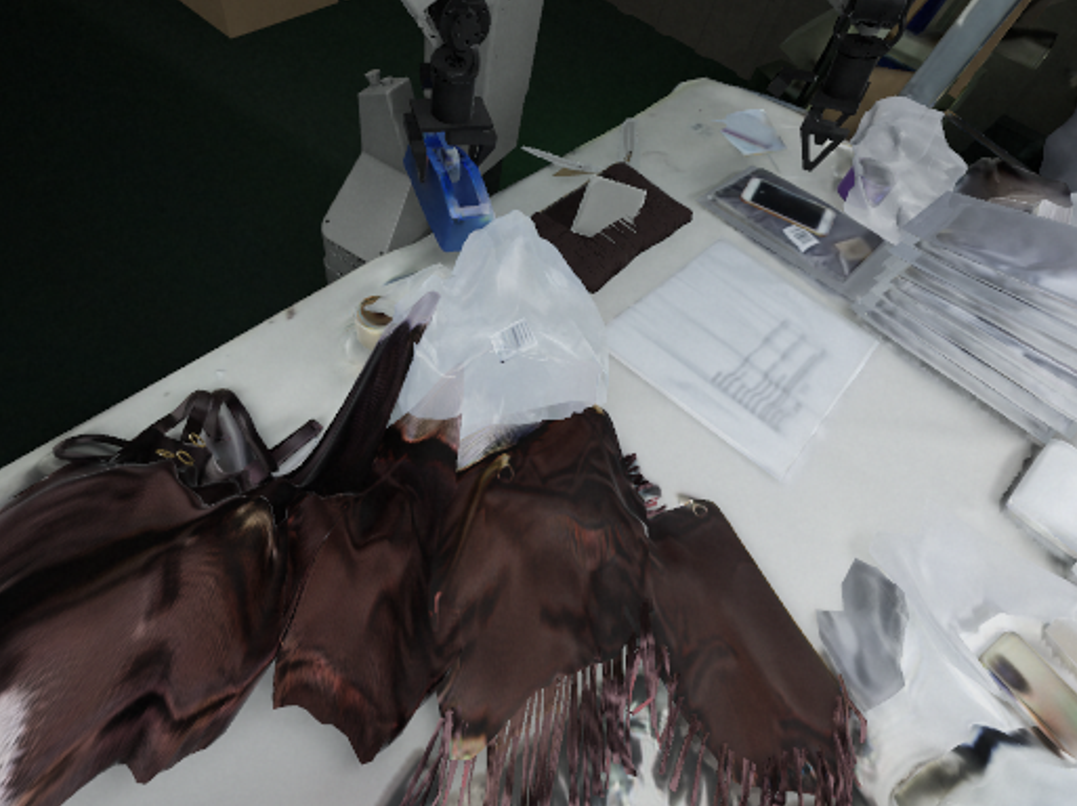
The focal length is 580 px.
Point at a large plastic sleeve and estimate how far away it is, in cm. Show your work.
Location: (748, 332)
Edge pixels: (657, 286), (828, 406)
Size in pixels = sqrt((828 - 657)^2 + (406 - 286)^2) = 209 px
Physical size: about 31.1 cm
Distance from the camera = focal length * physical size / size in pixels = 580 * 31.1 / 209 = 86.3 cm
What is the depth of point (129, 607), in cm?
47.1
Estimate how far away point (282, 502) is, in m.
0.600
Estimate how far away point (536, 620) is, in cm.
61.5
